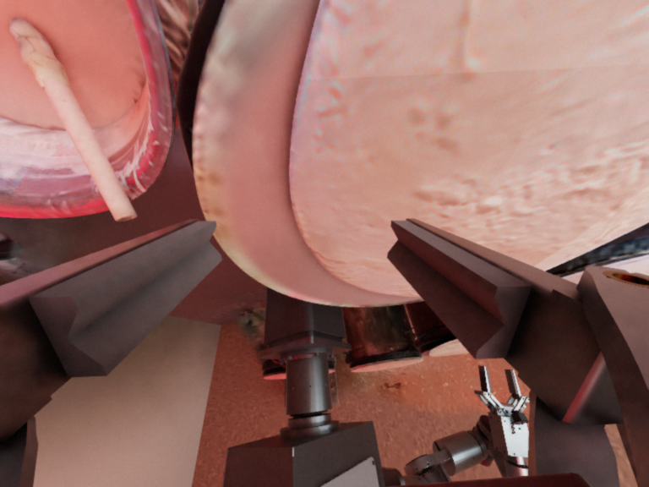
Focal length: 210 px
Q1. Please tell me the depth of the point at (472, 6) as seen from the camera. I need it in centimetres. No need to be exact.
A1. Around 7 cm

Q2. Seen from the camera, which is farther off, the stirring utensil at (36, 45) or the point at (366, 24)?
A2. The stirring utensil at (36, 45)

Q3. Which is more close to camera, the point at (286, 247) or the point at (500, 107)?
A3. The point at (500, 107)

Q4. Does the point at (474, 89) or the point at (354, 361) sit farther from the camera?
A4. The point at (354, 361)

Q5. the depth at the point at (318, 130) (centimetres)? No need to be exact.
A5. Around 10 cm

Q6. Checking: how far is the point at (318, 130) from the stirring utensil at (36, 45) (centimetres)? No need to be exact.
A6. Around 39 cm

